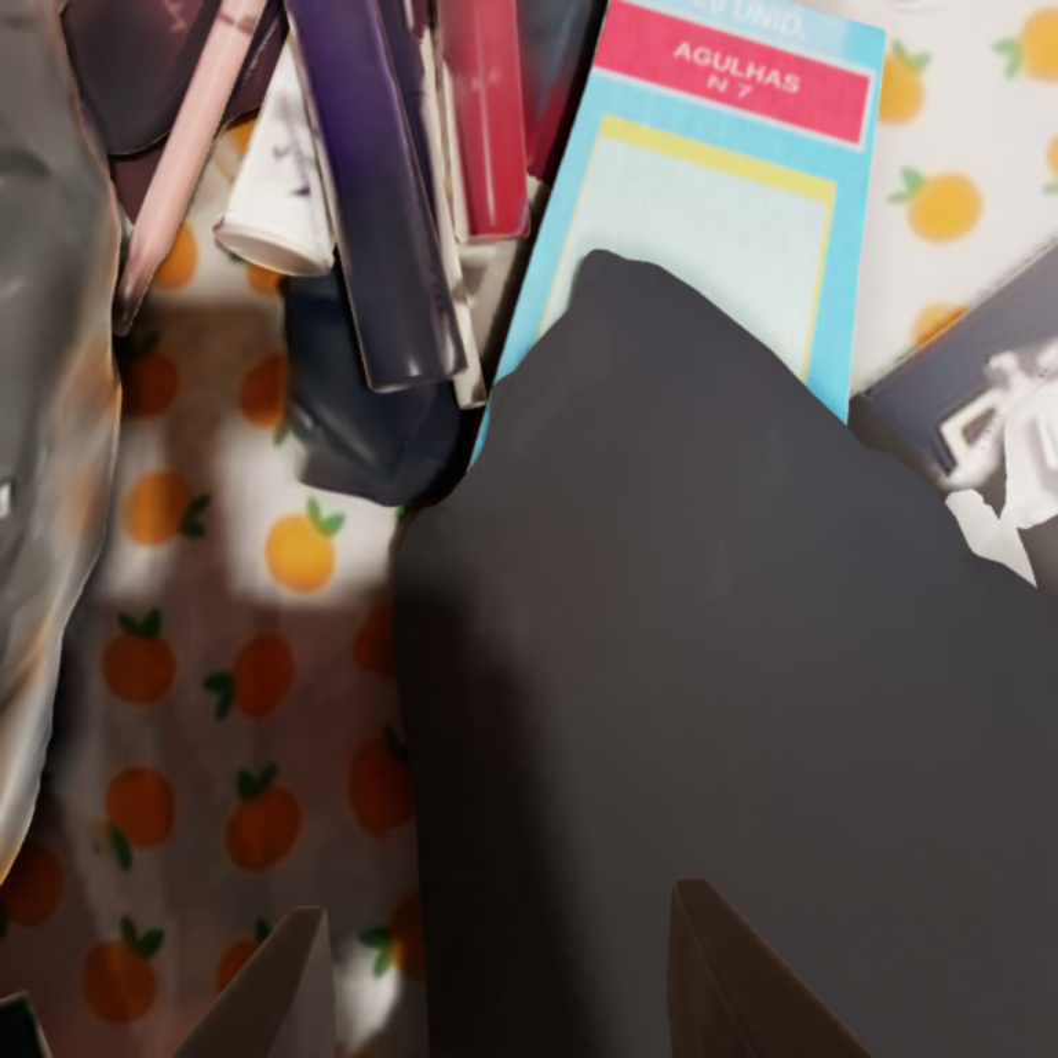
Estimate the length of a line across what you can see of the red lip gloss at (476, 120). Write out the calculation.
Real size ≈ 1.7 cm
Opposite edges: (446, 122), (523, 117)
Apparent size = √((523 - 446)² + (122 - 117)²) = 77 px
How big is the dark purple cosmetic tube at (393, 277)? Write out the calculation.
Real size ≈ 6.0 cm
Opposite edges: (352, 110), (421, 387)
Apparent size = √((421 - 352)² + (387 - 110)²) = 285 px
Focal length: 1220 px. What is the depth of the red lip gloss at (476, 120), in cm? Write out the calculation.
Depth = focal length × real size / apparent size = 1220 × 1.7 / 77 = 26.9 cm
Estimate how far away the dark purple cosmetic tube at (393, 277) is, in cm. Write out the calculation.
Depth = focal length × real size / apparent size = 1220 × 6.0 / 285 = 25.7 cm
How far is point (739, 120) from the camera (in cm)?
26.9
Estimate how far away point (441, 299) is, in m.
0.266
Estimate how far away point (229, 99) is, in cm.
29.2
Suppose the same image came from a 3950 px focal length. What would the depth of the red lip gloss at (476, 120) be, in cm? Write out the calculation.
Depth = focal length × real size / apparent size = 3950 × 1.7 / 77 = 87.2 cm
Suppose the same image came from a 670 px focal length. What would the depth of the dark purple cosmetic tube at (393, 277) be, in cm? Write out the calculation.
Depth = focal length × real size / apparent size = 670 × 6.0 / 285 = 14.1 cm
